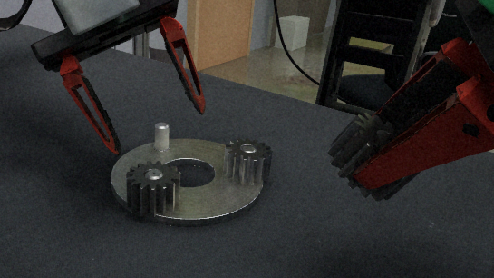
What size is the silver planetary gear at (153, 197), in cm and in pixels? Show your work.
True size ≈ 4.4 cm
Opposite edges: (153, 163), (153, 217)
Size in pixels = 217 − 163 = 54 px
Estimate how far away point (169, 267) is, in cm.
26.8
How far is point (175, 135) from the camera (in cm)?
45.3
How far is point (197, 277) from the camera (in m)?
0.261
